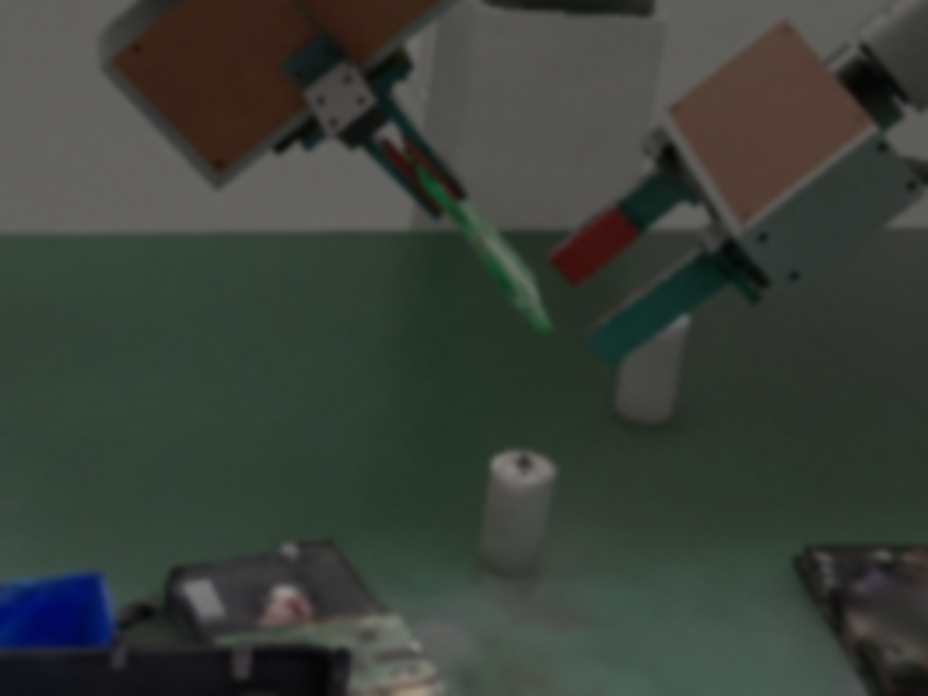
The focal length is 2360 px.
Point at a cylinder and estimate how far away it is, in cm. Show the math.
Pixel: (523, 470)
Edges: (506, 576), (526, 451)
Apparent size = sqrt((526 - 506)**2 + (576 - 451)**2) = 127 px
Real size ~ 6.8 cm
Depth = focal length * real size / apparent size = 2360 * 6.8 / 127 = 126.4 cm
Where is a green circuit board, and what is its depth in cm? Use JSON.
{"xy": [481, 236], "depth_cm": 113.7}
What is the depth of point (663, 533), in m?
1.306
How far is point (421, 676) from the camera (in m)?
1.096
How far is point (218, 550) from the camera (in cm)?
123.1
